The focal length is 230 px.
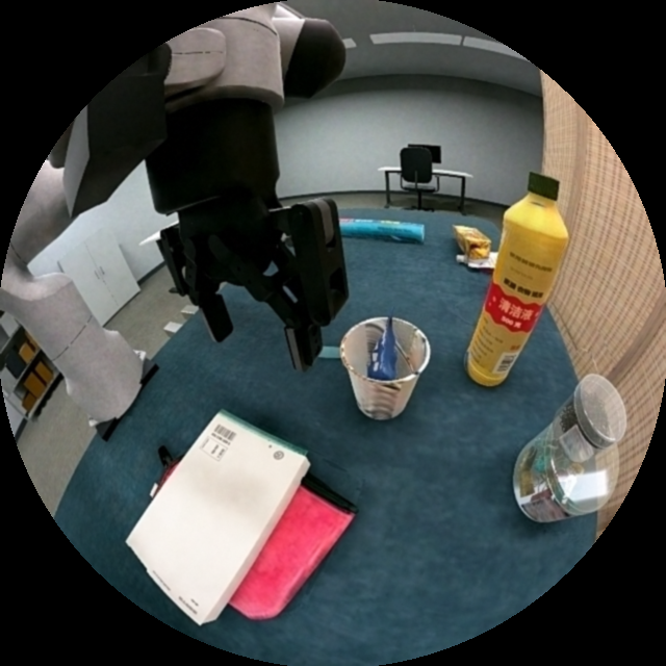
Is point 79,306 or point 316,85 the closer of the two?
point 316,85

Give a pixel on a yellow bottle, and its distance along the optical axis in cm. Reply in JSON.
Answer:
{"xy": [523, 222], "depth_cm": 11.8}

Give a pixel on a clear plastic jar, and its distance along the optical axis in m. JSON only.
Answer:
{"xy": [534, 488], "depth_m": 0.109}

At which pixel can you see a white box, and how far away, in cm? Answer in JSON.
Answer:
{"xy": [255, 484], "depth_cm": 15.8}

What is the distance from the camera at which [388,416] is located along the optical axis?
22.2 centimetres

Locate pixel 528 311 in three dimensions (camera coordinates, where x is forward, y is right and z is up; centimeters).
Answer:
(15.2, 17.2, 1.9)

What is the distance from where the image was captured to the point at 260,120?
72mm

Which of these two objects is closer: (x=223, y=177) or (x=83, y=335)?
(x=223, y=177)

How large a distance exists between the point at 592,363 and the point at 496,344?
0.951 m

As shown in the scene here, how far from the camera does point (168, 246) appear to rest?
0.133 metres

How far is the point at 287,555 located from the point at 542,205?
338 millimetres

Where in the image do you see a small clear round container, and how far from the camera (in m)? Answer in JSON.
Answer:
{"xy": [565, 426], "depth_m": 0.099}

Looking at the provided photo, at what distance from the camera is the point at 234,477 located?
0.163 metres

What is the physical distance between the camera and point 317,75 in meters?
0.108

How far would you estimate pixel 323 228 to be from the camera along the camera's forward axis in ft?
0.297

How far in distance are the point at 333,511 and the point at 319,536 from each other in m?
0.026

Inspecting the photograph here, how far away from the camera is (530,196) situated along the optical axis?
4.42 inches

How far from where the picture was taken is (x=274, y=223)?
0.099 meters

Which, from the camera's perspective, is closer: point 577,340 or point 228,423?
point 228,423

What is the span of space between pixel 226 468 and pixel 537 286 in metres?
0.311

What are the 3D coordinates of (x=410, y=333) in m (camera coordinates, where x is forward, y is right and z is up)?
(0.210, 0.073, 0.000)
